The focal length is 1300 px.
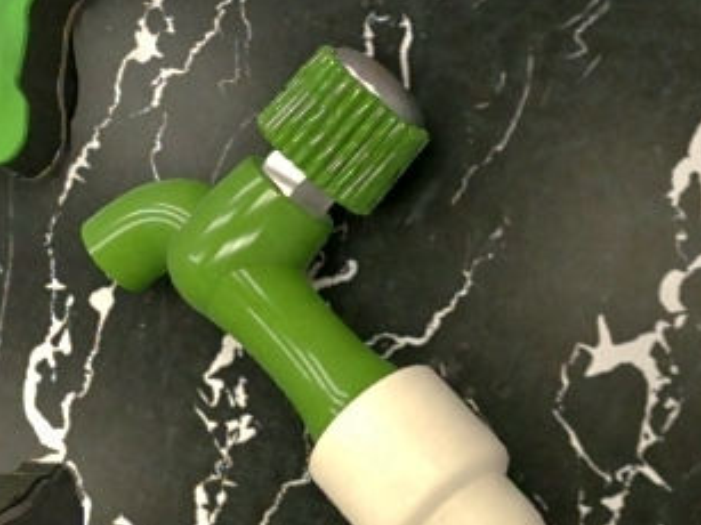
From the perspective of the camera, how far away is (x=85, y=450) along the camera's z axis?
347mm

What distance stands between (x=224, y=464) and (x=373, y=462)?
67 millimetres

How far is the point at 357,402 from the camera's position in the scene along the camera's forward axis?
11.12 inches

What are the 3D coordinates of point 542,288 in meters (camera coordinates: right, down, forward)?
(0.046, 0.006, 0.311)

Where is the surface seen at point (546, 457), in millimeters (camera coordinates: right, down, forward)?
(47, 46, 303)

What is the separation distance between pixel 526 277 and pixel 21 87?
0.14 metres

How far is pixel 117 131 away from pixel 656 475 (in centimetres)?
17.1

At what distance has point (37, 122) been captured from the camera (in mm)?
352

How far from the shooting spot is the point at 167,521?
335 millimetres

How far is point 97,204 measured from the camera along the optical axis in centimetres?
35.8

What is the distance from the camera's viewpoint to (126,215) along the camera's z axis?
327 mm

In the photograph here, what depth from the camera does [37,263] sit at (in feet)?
1.19

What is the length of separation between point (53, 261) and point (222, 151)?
5.6 cm

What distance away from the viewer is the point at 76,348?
353mm

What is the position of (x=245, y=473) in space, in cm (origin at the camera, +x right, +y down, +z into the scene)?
(-2.7, 5.4, 33.0)

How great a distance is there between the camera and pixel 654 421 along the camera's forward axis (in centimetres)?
29.6
